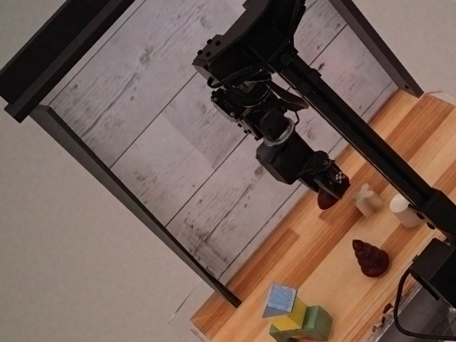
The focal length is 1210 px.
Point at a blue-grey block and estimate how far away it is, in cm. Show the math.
Location: (277, 307)
Edges: (276, 316), (284, 286)
Size in pixels = √((284 − 276)² + (316 − 286)²) = 31 px
Physical size ≈ 3.3 cm
Depth = focal length × physical size / size in pixels = 1210 × 3.3 / 31 = 128.8 cm
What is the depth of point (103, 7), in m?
1.27
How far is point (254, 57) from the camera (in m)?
0.98
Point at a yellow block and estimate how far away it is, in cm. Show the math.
Location: (288, 319)
Edges: (277, 328), (307, 305)
Size in pixels = √((307 − 277)² + (328 − 305)²) = 38 px
Physical size ≈ 4.1 cm
Depth = focal length × physical size / size in pixels = 1210 × 4.1 / 38 = 130.6 cm
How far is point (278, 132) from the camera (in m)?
1.30
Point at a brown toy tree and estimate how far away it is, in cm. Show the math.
Location: (379, 263)
Edges: (354, 252), (386, 268)
Size in pixels = √((386 − 354)² + (268 − 252)²) = 36 px
Physical size ≈ 4.0 cm
Depth = focal length × physical size / size in pixels = 1210 × 4.0 / 36 = 134.4 cm
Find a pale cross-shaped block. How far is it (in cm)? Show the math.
Location: (367, 194)
Edges: (359, 191), (374, 210)
Size in pixels = √((374 − 359)² + (210 − 191)²) = 24 px
Physical size ≈ 2.8 cm
Depth = focal length × physical size / size in pixels = 1210 × 2.8 / 24 = 141.2 cm
